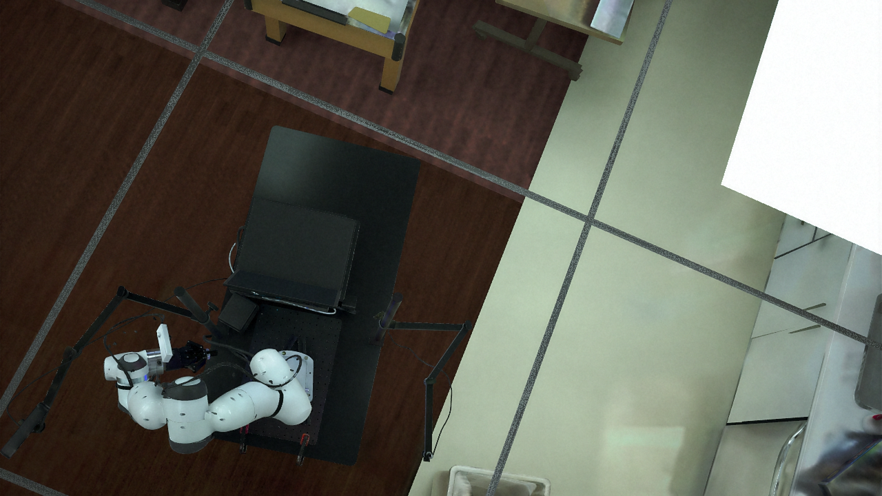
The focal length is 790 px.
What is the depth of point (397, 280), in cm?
382.8
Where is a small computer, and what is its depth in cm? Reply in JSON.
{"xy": [238, 316], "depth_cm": 282.3}
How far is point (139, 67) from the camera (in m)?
3.910
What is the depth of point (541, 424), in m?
3.754
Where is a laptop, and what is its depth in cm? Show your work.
Location: (293, 240)
Opposite edges: (243, 242), (347, 265)
Apparent span = sqrt((347 - 243)^2 + (265 - 242)^2) = 107 px
Physical span: about 37.3 cm
Distance from the camera = focal length * physical span / apparent span = 790 * 37.3 / 107 = 275.4 cm
